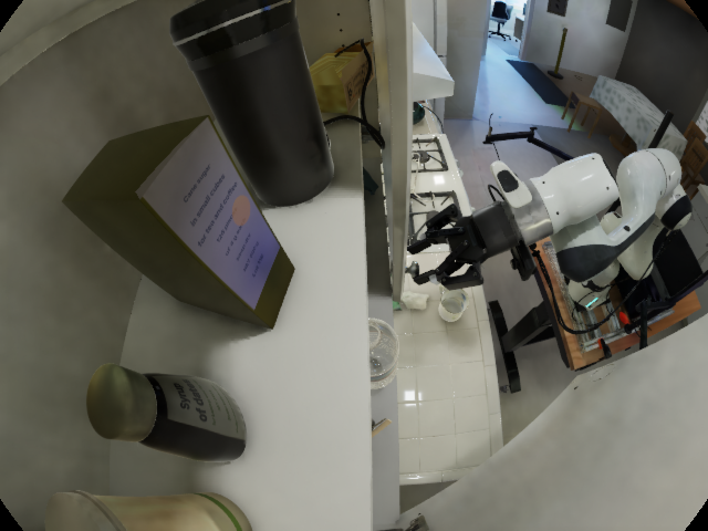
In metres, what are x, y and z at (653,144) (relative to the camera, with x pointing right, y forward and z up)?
(1.028, 0.558, 0.416)

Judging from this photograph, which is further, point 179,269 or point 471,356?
point 471,356

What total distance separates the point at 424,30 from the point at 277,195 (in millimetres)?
2010

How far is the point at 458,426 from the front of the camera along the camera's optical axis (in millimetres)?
745

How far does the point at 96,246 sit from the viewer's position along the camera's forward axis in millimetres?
202

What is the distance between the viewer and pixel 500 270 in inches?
77.59

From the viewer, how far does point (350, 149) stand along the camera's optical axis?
319 mm

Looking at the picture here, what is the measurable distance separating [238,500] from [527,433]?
390 millimetres

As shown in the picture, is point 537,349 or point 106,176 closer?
point 106,176

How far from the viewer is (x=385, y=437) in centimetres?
36.6

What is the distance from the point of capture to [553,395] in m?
1.47

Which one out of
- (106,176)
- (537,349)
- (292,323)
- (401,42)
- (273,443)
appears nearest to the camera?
(106,176)

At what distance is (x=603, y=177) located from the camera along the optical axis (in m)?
0.27

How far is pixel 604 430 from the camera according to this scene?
0.560ft

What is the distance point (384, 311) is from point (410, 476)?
59.6 centimetres

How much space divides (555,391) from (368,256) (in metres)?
1.82

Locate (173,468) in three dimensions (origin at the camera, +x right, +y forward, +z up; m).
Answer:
(-0.146, 0.163, -0.164)
